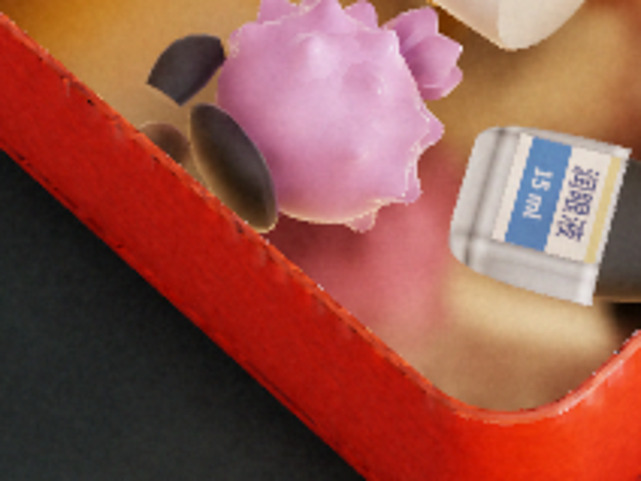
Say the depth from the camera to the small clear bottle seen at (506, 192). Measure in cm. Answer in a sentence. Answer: In camera coordinates, the small clear bottle seen at (506, 192) has a depth of 40.4 centimeters.
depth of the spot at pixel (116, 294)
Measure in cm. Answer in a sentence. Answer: The scene depth at the spot at pixel (116, 294) is 42.2 centimeters.
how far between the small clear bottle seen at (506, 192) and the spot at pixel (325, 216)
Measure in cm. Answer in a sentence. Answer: Measured in 3D, the distance from the small clear bottle seen at (506, 192) to the spot at pixel (325, 216) is 3.4 centimeters.
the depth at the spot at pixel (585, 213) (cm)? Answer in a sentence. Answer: The camera is separated from the spot at pixel (585, 213) by 40.1 centimeters.
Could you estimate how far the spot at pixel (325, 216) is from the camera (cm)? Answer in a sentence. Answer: The spot at pixel (325, 216) has a depth from the camera of 40.0 centimeters.
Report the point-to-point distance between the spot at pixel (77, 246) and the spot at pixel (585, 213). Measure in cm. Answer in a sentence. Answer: The distance of the spot at pixel (77, 246) from the spot at pixel (585, 213) is about 9.9 centimeters.
